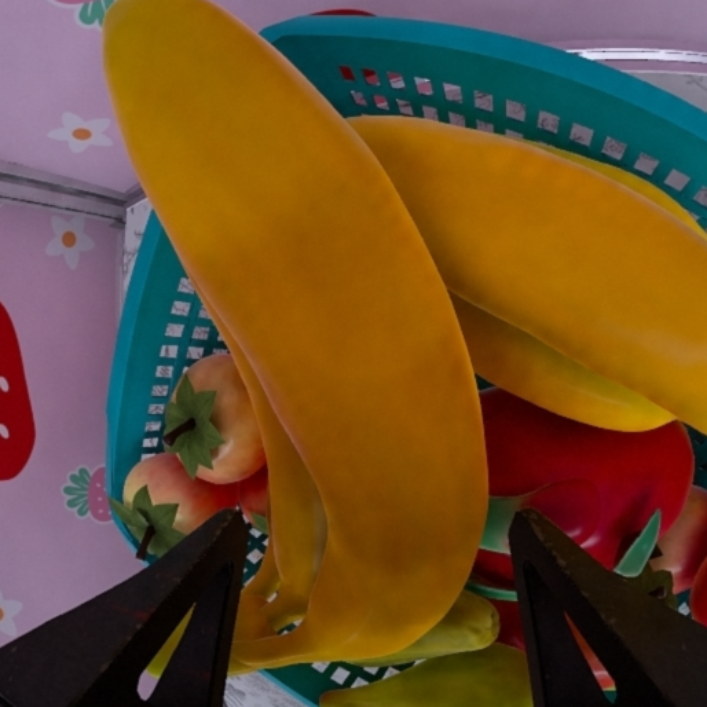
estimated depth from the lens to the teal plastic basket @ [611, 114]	2.6 inches
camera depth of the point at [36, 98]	6.1 inches
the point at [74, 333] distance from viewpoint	12.9 inches
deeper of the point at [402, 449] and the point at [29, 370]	The point at [29, 370]
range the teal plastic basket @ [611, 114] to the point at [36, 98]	13.1 inches
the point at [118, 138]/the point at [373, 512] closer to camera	The point at [373, 512]
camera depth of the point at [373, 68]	3.9 inches
